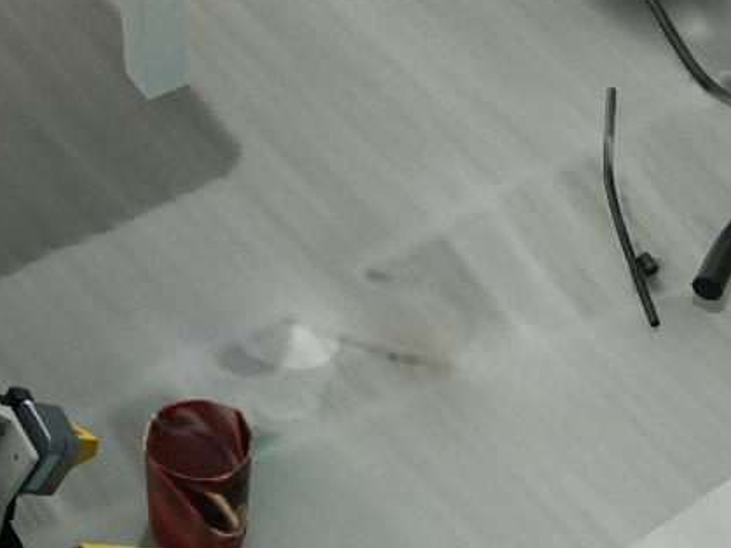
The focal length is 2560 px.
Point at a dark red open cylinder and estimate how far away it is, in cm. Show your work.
Position in the image: (189, 505)
Edges: (146, 479), (249, 479)
Size in the image = 249 - 146 = 103 px
Real size ≈ 6.3 cm
Distance = focal length · real size / size in the image = 2560 · 6.3 / 103 = 156.6 cm
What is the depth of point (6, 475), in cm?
145.1
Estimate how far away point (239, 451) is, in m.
1.621
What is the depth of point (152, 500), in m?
1.600
